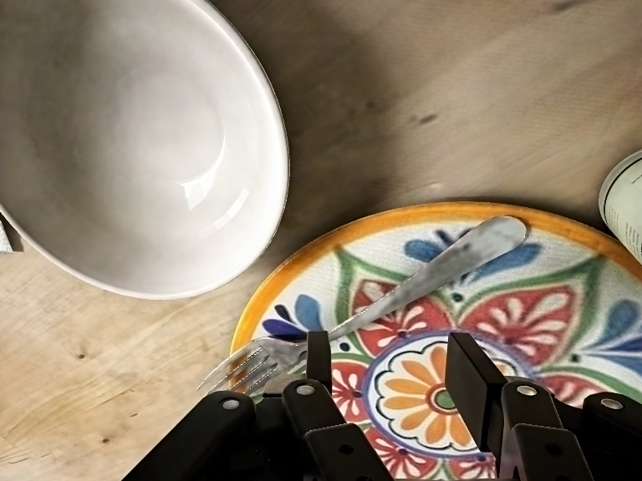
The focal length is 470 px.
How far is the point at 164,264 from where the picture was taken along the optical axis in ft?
0.780

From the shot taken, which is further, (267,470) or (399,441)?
(399,441)

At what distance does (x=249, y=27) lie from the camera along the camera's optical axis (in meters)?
0.213

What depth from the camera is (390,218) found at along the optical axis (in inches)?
8.87

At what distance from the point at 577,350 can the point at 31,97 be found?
0.303 metres

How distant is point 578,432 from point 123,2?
0.724 ft

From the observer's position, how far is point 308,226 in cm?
25.4

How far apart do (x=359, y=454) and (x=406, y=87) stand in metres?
0.170

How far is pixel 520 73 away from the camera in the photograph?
20.4 centimetres

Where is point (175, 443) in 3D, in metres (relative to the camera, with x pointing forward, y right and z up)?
(0.098, -0.031, -0.043)

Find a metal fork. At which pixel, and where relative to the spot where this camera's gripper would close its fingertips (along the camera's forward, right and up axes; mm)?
(502, 234), offset (50, 61, 44)

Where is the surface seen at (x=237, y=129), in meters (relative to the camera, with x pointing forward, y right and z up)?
(0.225, -0.040, 0.053)

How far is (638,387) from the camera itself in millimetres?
251

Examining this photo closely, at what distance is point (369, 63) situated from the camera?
0.212 metres

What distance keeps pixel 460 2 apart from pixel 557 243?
11.6cm

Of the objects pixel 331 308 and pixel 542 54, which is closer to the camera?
pixel 542 54

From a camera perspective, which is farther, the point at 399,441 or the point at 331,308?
the point at 399,441

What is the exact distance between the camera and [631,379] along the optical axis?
0.250m
